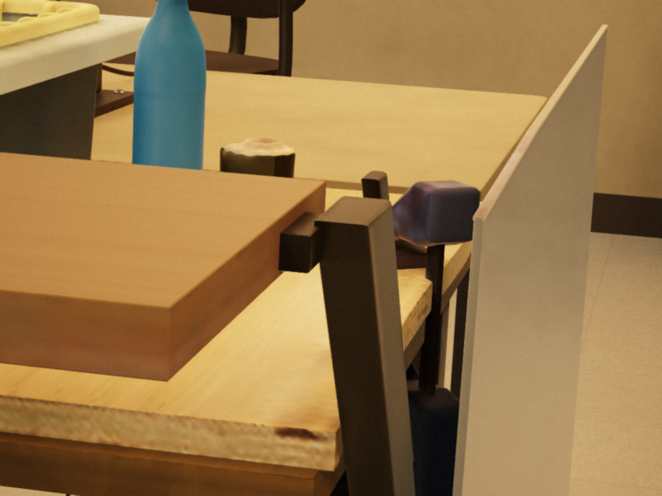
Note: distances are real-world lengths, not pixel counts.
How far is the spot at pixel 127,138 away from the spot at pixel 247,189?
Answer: Roughly 675 mm.
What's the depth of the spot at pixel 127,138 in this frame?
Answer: That's 1156 mm.
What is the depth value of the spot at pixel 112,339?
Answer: Roughly 369 mm.
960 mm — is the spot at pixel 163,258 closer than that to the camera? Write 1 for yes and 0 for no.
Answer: 1
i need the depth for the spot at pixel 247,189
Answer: Its depth is about 492 mm.
